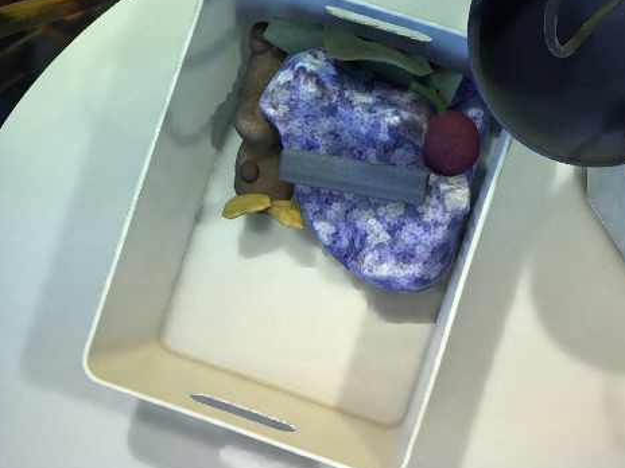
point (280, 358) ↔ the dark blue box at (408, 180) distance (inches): 9.6
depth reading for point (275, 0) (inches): 39.8
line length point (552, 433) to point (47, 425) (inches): 20.0
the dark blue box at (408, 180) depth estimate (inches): 37.6
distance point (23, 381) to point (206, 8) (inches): 17.4
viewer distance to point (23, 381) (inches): 44.9
